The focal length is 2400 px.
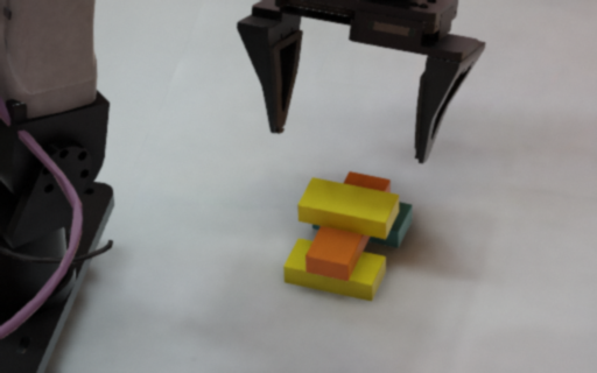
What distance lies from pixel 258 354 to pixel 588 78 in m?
0.361

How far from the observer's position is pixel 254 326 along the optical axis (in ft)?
4.954

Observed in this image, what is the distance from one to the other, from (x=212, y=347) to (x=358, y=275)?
105 millimetres

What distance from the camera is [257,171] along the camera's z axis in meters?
1.629

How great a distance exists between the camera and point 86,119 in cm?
138.8

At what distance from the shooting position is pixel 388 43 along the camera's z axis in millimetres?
1451

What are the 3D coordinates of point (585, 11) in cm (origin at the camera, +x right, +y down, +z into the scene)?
(21.1, -12.9, 176.4)

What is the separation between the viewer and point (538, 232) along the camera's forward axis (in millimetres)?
1574

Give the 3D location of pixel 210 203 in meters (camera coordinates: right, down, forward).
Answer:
(-0.059, 0.011, 1.604)

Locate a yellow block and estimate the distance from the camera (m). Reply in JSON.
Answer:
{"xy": [324, 208], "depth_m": 1.530}

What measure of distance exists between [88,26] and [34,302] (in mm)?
163

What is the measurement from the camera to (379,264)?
1532 millimetres

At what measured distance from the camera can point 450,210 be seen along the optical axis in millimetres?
1593

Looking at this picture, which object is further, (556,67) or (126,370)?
(556,67)

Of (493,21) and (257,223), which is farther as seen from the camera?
(493,21)

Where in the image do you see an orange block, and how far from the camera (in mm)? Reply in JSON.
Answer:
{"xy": [339, 262], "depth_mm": 1512}

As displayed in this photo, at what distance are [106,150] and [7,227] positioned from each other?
0.851ft

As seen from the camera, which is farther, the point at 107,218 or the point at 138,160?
the point at 138,160

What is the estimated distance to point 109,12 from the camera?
1776 mm
